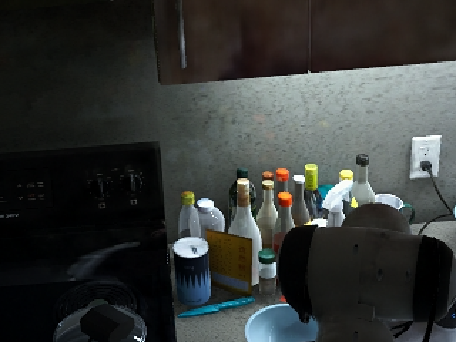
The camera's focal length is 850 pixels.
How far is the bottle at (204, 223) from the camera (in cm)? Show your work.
Physical span ≈ 8.7 cm
Edge pixels: (188, 225), (224, 222)
Span in the image = √((224 − 188)² + (225 − 222)²) = 36 px
Distance from the camera = focal length × physical span / span in the image = 850 × 8.7 / 36 = 205.4 cm
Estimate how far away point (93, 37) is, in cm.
196.7
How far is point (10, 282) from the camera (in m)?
2.050
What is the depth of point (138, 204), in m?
2.024
